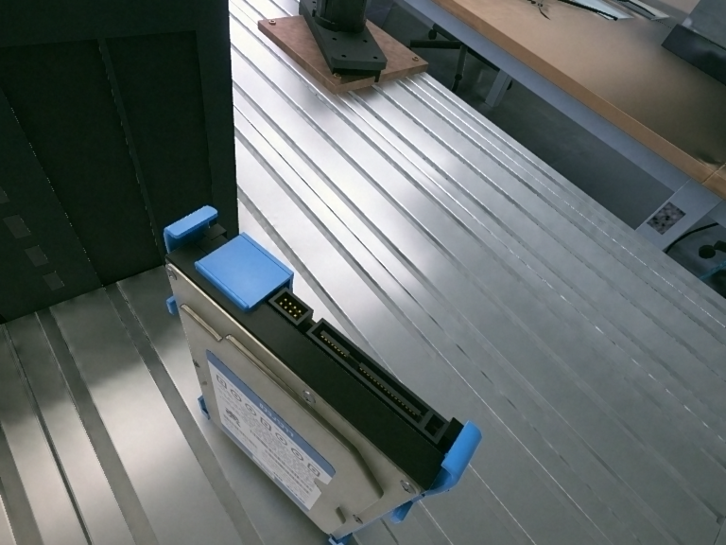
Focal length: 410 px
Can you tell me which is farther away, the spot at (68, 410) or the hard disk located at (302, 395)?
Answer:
spot at (68, 410)
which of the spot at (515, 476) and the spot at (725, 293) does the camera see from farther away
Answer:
spot at (725, 293)
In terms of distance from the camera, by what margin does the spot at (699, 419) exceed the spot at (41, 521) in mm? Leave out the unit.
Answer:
116
